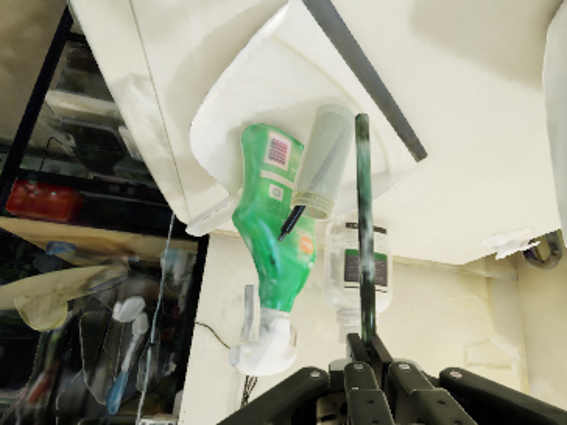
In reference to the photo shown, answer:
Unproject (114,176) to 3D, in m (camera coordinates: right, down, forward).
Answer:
(-0.679, -0.095, 1.344)

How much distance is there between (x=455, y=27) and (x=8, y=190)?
3.952 ft

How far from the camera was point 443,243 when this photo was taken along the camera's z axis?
0.60 meters

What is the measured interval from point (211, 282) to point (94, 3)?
1.757ft

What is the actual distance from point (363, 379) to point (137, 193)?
107.4 cm

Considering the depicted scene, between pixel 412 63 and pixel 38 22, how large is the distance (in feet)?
5.87

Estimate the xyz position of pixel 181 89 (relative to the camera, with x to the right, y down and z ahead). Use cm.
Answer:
(-9.5, -10.6, 33.4)

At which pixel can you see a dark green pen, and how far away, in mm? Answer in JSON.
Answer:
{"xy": [366, 257], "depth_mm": 154}

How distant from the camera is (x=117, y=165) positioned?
1.26m

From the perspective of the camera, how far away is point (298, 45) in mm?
271

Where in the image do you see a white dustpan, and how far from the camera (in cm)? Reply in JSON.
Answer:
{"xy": [290, 80], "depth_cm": 30.8}

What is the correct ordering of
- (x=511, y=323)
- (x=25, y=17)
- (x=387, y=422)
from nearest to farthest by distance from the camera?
(x=387, y=422) < (x=511, y=323) < (x=25, y=17)

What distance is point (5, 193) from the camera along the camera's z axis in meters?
0.98

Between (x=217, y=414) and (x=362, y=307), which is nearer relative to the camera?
(x=362, y=307)

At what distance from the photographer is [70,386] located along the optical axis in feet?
3.43

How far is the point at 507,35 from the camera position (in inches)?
9.86

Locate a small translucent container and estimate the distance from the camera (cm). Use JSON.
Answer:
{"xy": [329, 142], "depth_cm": 29.7}

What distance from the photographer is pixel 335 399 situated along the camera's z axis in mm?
98

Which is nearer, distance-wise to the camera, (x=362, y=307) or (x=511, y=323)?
(x=362, y=307)

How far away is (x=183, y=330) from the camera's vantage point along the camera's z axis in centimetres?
85.4
